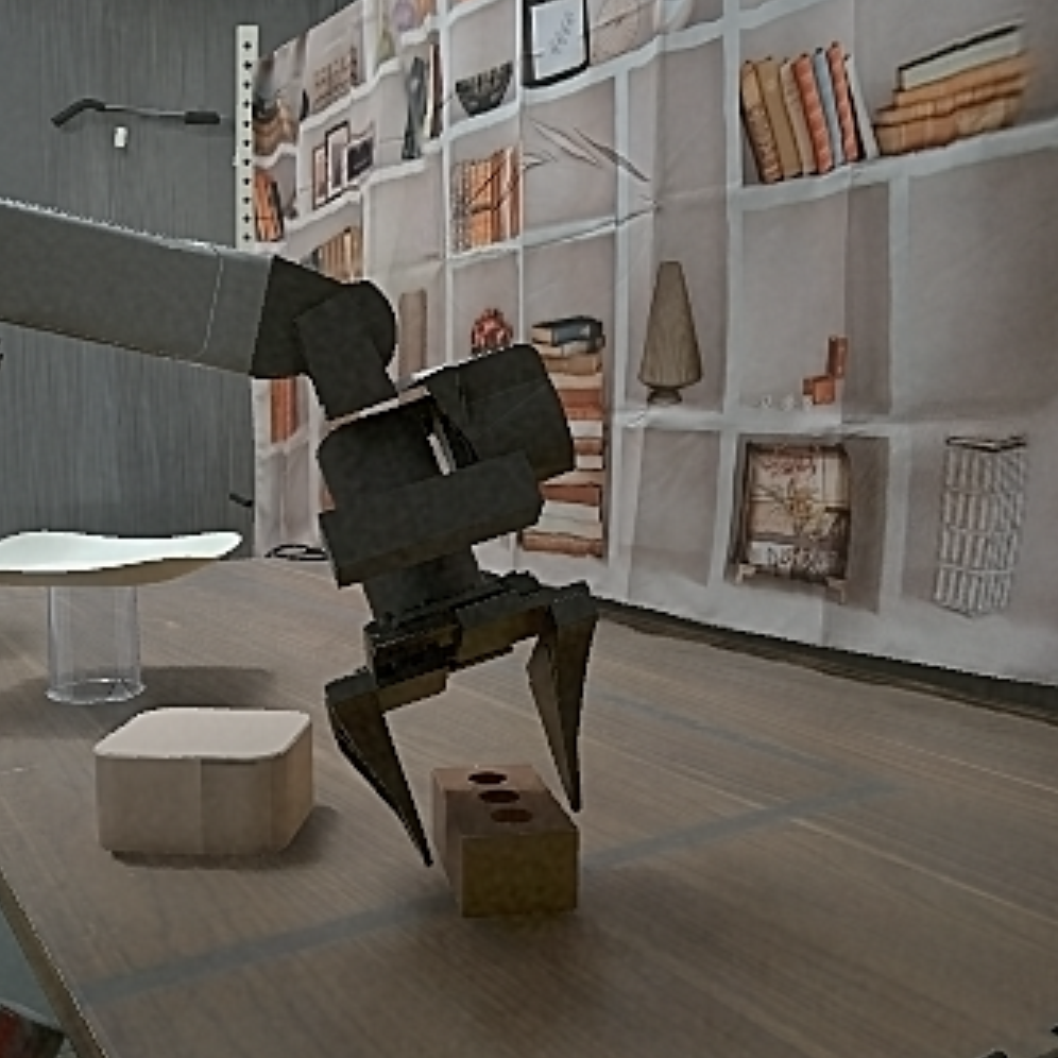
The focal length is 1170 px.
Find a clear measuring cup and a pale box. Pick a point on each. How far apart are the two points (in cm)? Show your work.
Clear measuring cup: at (90, 667), depth ≈ 91.7 cm
Pale box: at (256, 782), depth ≈ 59.6 cm
Difference in the image plane ≈ 18.8 cm
Depth difference = 91.7 - 59.6 = 32.1 cm
Distance = sqrt(difference in the image plane^2 + depth difference^2) = sqrt(18.8^2 + 32.1^2) = 37.2 cm
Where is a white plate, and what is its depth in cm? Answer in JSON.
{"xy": [90, 559], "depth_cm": 102.3}
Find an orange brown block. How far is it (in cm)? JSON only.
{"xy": [501, 826], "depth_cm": 53.2}
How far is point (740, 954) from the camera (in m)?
0.491
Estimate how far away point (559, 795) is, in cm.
69.5
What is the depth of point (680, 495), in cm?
115.2
